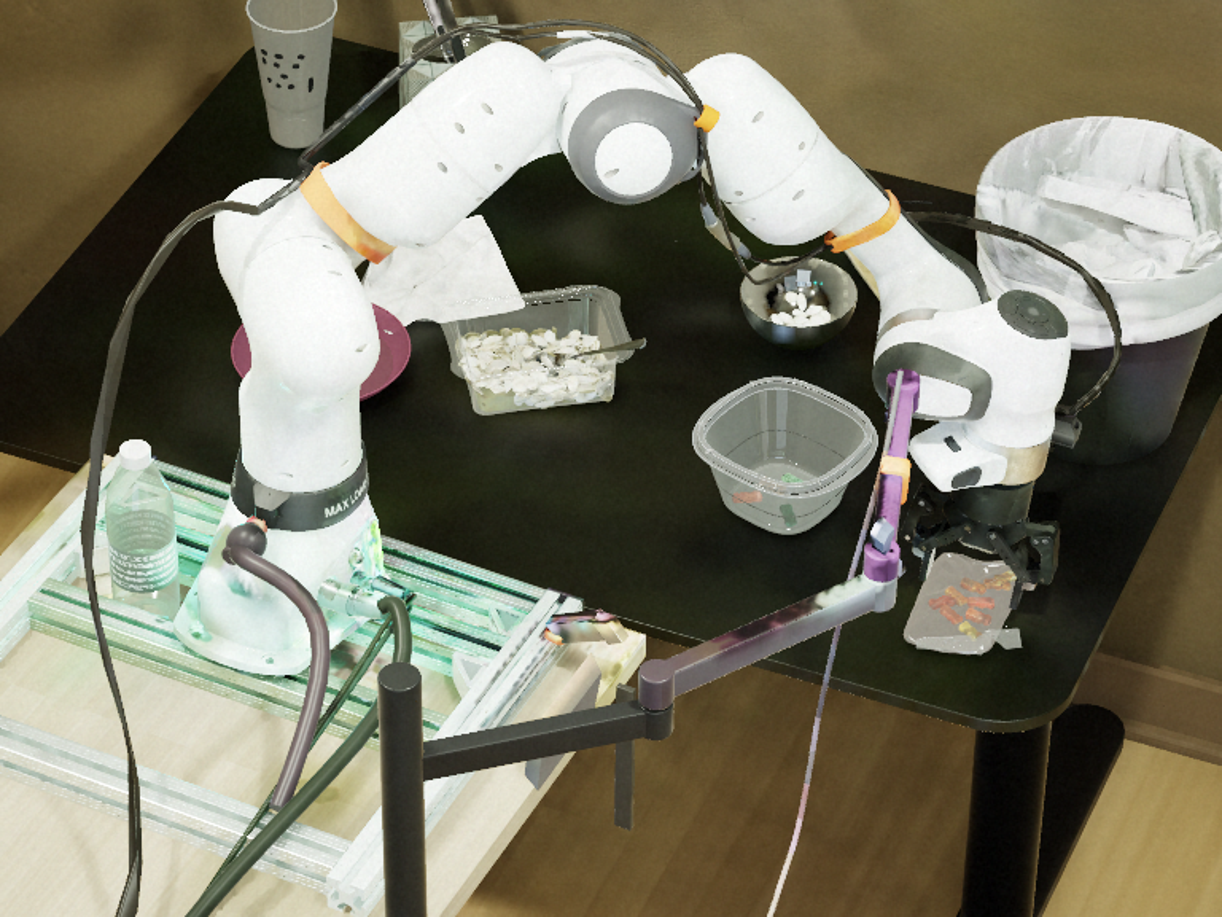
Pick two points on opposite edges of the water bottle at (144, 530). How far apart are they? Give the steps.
Physical span: about 6.3 cm
Edges: (106, 533), (174, 528)
Span in the image = sqrt((174 - 106)^2 + (533 - 528)^2) = 68 px
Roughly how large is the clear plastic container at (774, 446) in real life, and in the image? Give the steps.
Physical span: about 15.7 cm
Edges: (717, 401), (842, 494)
Span in the image = sqrt((842 - 717)^2 + (494 - 401)^2) = 156 px
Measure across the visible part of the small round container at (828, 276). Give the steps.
Physical span: about 12.5 cm
Edges: (747, 320), (857, 291)
Span in the image = sqrt((857 - 747)^2 + (320 - 291)^2) = 114 px
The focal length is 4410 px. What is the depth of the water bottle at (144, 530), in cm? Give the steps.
Distance from the camera = focal length * physical span / span in the image = 4410 * 6.3 / 68 = 408.6 cm
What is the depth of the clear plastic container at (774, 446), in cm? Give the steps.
Distance from the camera = focal length * physical span / span in the image = 4410 * 15.7 / 156 = 443.8 cm
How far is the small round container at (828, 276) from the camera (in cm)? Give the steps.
Distance from the camera = focal length * physical span / span in the image = 4410 * 12.5 / 114 = 483.6 cm
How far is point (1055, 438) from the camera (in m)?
4.21
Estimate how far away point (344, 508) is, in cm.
407.6
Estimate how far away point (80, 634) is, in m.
4.16
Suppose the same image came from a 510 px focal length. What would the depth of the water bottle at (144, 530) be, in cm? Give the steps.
Distance from the camera = focal length * physical span / span in the image = 510 * 6.3 / 68 = 47.2 cm
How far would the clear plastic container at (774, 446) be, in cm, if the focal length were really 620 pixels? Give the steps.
Distance from the camera = focal length * physical span / span in the image = 620 * 15.7 / 156 = 62.4 cm
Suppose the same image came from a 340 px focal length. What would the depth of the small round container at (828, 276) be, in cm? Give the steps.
Distance from the camera = focal length * physical span / span in the image = 340 * 12.5 / 114 = 37.3 cm
